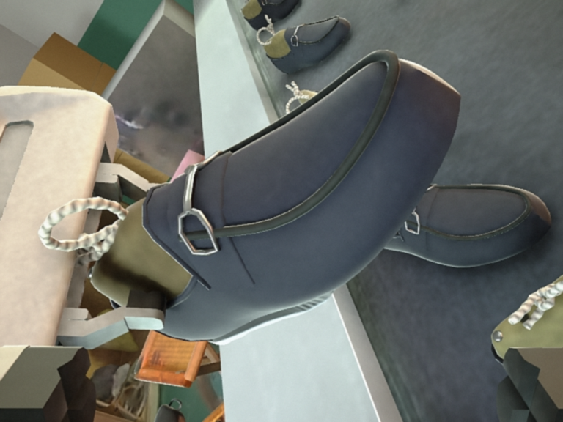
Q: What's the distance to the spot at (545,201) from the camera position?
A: 45.4 cm.
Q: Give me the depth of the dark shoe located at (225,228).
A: 20.8 cm.
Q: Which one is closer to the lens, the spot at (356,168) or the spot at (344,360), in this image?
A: The spot at (356,168).
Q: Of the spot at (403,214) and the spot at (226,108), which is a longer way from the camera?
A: The spot at (226,108).
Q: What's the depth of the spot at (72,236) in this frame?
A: 25.2 cm.
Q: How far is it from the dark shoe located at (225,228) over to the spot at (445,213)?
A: 31.8 cm.
